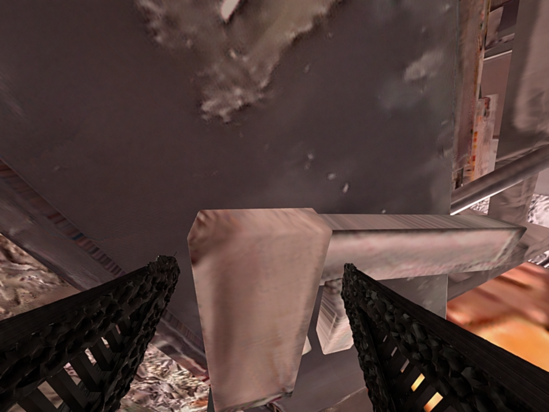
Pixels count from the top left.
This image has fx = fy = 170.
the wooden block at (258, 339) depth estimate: 0.102 meters
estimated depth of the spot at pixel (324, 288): 0.128 meters
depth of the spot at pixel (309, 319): 0.104 meters
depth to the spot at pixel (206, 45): 0.092 meters
